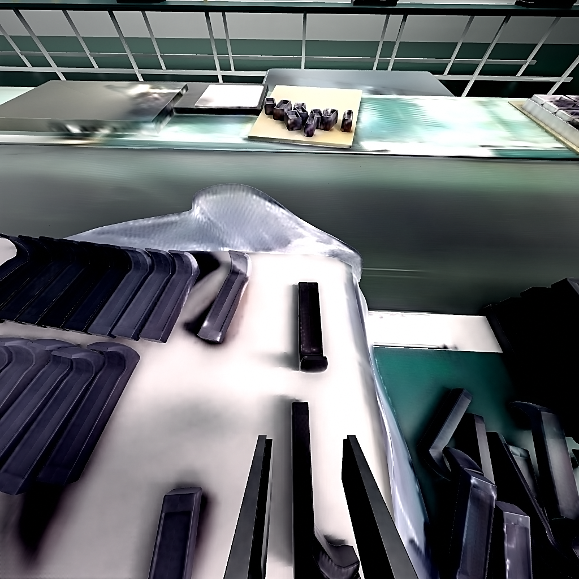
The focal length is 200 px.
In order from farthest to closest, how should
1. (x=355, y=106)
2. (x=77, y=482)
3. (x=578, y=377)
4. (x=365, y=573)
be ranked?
1. (x=355, y=106)
2. (x=578, y=377)
3. (x=77, y=482)
4. (x=365, y=573)

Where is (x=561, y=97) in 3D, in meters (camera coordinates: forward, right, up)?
(0.688, 0.945, 0.667)

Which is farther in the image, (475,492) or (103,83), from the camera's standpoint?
(103,83)

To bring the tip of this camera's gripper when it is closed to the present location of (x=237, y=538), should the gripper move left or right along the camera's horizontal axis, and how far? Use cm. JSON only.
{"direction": "left", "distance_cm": 2.6}

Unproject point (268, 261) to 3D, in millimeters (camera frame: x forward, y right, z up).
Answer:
(254, -26, 36)

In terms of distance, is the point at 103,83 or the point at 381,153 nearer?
the point at 381,153

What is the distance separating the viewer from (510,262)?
0.376 metres

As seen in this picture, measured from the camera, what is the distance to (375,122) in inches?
26.57

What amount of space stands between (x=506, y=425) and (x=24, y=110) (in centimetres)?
138.7

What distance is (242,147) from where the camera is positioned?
0.581 meters

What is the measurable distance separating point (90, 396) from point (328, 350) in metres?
0.210

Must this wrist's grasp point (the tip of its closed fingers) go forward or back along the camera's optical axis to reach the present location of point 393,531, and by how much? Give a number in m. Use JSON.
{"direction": "back", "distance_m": 0.037}

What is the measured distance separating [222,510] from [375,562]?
0.130m

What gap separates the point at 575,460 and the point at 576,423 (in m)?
0.063

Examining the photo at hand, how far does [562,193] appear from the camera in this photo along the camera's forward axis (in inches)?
19.15

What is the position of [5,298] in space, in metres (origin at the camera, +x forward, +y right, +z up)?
(0.212, -0.304, -0.009)

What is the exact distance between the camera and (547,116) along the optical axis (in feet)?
2.136

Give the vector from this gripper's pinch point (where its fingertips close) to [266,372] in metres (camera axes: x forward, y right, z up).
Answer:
(0.084, -0.031, 0.007)

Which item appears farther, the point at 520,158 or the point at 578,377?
the point at 520,158

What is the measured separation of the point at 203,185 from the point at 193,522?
0.573m

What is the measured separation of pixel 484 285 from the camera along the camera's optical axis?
1.146 feet

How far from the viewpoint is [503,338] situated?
0.286 m

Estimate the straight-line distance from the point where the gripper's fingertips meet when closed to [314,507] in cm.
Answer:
8.0

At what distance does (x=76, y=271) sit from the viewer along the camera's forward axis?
0.756 feet

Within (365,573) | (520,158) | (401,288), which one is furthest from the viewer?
(520,158)

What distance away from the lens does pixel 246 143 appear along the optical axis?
0.591 m

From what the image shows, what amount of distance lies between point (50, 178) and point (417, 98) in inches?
49.21
